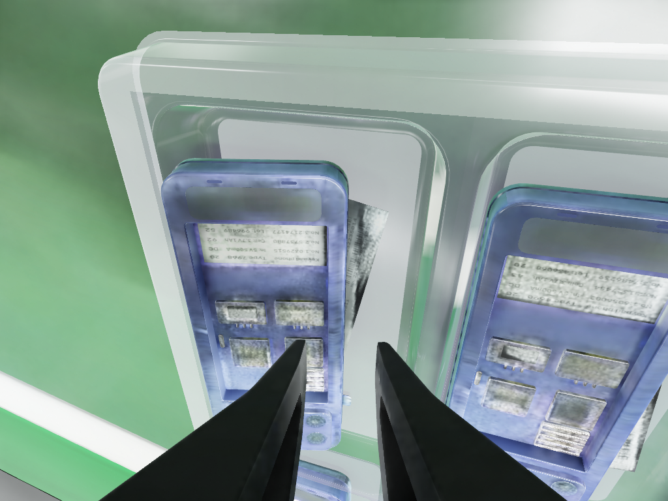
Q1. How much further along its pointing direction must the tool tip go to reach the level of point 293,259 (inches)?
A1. 1.0 inches.

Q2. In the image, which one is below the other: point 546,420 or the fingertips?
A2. Point 546,420.

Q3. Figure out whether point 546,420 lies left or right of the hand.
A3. Right.

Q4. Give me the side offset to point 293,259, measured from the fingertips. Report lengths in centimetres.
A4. Left 1.6 centimetres.

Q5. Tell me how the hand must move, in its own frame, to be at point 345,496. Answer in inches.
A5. Right 0.1 inches, down 4.8 inches and forward 1.4 inches.

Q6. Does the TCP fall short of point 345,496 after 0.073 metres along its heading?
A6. No.

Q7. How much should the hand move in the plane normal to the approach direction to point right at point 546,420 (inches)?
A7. Right 2.8 inches and down 1.3 inches.

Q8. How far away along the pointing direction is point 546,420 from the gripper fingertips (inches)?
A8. 0.3 inches.

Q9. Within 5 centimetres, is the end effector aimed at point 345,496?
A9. No.

